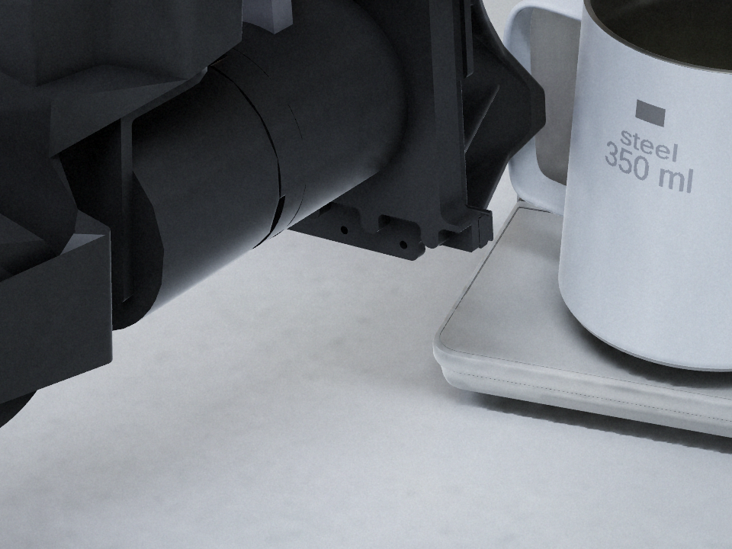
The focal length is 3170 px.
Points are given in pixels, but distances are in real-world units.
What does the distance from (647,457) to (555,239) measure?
3.66 inches

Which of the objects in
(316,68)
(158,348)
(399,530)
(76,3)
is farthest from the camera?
(158,348)

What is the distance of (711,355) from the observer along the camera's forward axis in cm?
88.7

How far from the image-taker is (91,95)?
2.414 feet

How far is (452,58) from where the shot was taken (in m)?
0.833

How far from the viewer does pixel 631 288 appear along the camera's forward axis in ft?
2.902

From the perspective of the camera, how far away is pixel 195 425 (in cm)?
92.5

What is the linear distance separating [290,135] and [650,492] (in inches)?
6.71

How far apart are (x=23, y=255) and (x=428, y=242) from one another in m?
0.154

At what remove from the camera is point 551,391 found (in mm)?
915

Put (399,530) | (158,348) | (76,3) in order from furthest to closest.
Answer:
(158,348)
(399,530)
(76,3)

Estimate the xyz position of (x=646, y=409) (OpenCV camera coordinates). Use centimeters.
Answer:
(8.0, 3.9, 90.8)

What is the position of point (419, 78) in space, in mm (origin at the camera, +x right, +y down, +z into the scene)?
(14, -51, 831)

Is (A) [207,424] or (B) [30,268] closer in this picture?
(B) [30,268]

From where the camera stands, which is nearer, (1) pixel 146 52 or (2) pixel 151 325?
(1) pixel 146 52

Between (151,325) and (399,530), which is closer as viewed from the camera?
(399,530)

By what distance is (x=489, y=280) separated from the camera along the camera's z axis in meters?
0.954

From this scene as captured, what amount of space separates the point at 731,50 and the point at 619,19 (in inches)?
1.55

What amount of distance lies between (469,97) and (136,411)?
0.448 ft

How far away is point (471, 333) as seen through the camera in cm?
92.7

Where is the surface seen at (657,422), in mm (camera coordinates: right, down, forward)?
(84, 42, 910)

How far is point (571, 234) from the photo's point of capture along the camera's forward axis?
35.52 inches

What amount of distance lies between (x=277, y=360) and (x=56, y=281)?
0.230m
